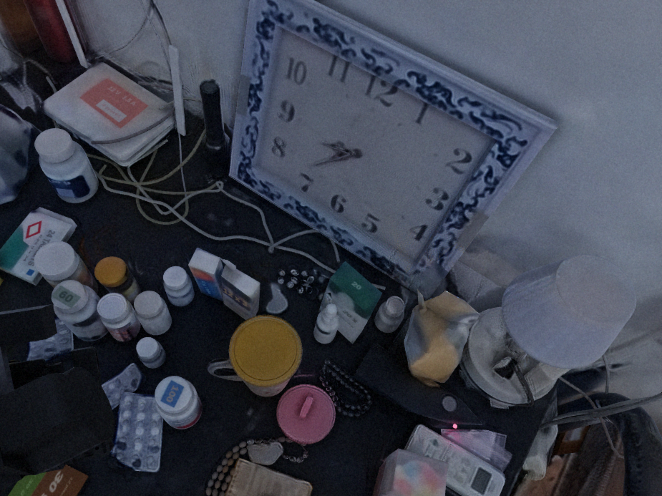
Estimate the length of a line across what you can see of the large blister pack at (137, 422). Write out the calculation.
Physical size ~ 9.3 cm
Edges: (133, 470), (141, 393)
Size in pixels = sqrt((141 - 133)**2 + (470 - 393)**2) = 77 px
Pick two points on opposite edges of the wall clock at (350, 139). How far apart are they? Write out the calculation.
Physical size ~ 37.9 cm
Edges: (239, 84), (493, 211)
Size in pixels = sqrt((493 - 239)**2 + (211 - 84)**2) = 284 px
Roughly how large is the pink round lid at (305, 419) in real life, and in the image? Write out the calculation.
Physical size ~ 7.5 cm
Edges: (305, 384), (305, 444)
Size in pixels = 444 - 384 = 60 px
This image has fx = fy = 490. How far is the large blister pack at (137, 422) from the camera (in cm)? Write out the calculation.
Depth = focal length * physical size / size in pixels = 490 * 9.3 / 77 = 59.2 cm
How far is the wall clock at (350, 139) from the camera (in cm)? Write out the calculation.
Depth = focal length * physical size / size in pixels = 490 * 37.9 / 284 = 65.4 cm
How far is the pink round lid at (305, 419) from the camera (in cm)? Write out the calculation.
Depth = focal length * physical size / size in pixels = 490 * 7.5 / 60 = 61.2 cm
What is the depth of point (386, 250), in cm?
72.1
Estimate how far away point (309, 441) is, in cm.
61.4
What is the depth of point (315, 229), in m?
0.770
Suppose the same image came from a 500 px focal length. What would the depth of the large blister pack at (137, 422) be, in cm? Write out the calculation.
Depth = focal length * physical size / size in pixels = 500 * 9.3 / 77 = 60.4 cm
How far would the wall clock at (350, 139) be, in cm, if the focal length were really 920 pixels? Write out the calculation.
Depth = focal length * physical size / size in pixels = 920 * 37.9 / 284 = 122.8 cm
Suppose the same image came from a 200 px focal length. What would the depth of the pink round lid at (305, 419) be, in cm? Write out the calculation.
Depth = focal length * physical size / size in pixels = 200 * 7.5 / 60 = 25.0 cm
